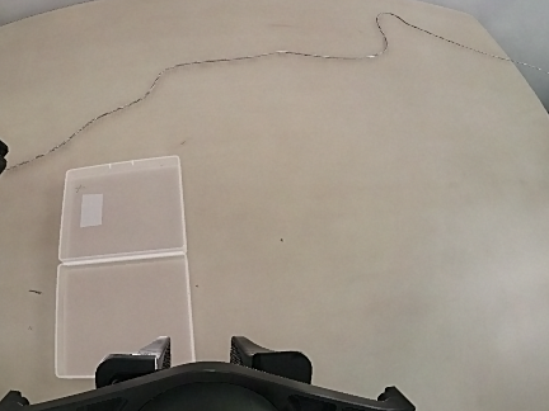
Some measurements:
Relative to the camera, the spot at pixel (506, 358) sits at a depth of 11 in.
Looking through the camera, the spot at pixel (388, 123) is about 15 in away.
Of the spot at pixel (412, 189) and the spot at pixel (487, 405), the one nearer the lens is the spot at pixel (487, 405).
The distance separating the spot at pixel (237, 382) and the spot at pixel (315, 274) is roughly 8 in.
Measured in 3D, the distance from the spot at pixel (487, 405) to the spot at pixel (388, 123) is 12 in.
